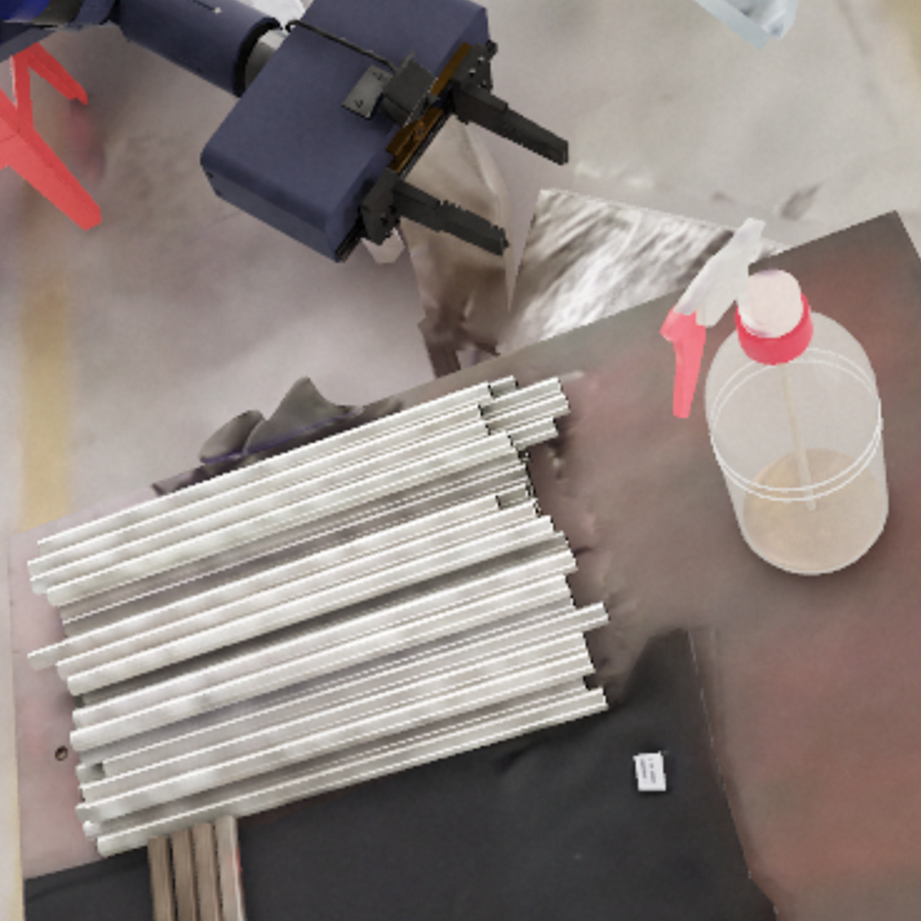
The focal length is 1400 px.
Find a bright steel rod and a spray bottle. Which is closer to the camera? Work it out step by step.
Bright steel rod: at (226, 692), depth ≈ 92.8 cm
Spray bottle: at (807, 409), depth ≈ 69.2 cm
Comparison: 69.2 < 92.8
Answer: spray bottle
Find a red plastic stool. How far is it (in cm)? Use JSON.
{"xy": [68, 196], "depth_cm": 219.0}
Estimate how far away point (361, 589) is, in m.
0.92
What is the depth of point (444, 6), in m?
0.73
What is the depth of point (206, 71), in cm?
77.3
